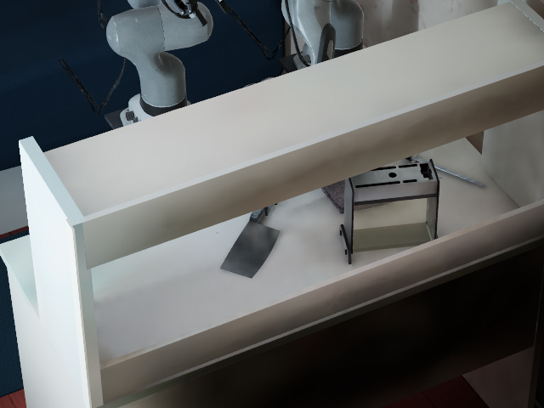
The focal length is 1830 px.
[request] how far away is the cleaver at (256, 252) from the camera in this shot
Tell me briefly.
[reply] 14.1 ft.
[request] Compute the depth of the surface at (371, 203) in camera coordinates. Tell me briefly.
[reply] The camera is 13.7 ft from the surface at (371, 203).
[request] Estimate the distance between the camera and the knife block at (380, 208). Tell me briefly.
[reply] Looks like 13.7 ft.
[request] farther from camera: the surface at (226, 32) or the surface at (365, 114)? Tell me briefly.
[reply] The surface at (226, 32), it's more distant.
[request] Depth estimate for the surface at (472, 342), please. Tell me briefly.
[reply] About 14.6 ft.
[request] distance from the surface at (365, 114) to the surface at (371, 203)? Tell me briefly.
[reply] I'd say 1.3 ft.
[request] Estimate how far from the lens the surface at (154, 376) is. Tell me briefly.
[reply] The camera is 13.0 ft from the surface at (154, 376).
